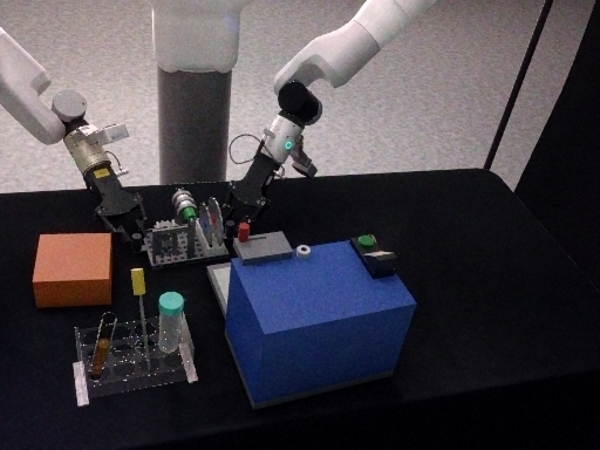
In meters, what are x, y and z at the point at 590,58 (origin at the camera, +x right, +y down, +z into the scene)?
(0.717, -0.413, 1.614)

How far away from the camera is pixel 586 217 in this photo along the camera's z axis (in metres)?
1.634

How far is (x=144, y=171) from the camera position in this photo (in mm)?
2632

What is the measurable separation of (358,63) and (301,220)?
328mm

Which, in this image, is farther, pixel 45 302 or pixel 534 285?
pixel 534 285

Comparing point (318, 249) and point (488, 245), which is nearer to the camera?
point (318, 249)

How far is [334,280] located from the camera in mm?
943

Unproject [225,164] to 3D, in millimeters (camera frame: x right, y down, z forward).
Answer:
(-186, -151, 1635)

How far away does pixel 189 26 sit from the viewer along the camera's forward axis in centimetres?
133.8

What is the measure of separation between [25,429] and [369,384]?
1.630 feet

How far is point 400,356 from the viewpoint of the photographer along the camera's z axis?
1066mm

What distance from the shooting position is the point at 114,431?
2.928 feet

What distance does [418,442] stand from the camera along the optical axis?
1.089 metres

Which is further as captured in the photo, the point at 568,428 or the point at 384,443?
the point at 568,428

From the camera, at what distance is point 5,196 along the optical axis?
1.249 meters

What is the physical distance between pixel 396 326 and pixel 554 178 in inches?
39.75

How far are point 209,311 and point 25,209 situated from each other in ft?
1.402
